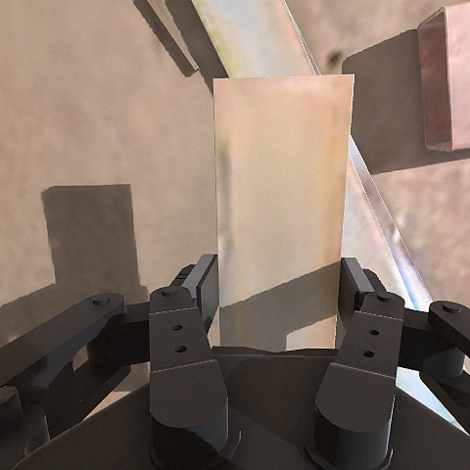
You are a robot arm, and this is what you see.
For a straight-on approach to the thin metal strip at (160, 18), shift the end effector 7.3 cm left and 12.7 cm up.
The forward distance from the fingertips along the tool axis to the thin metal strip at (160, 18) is 10.2 cm.
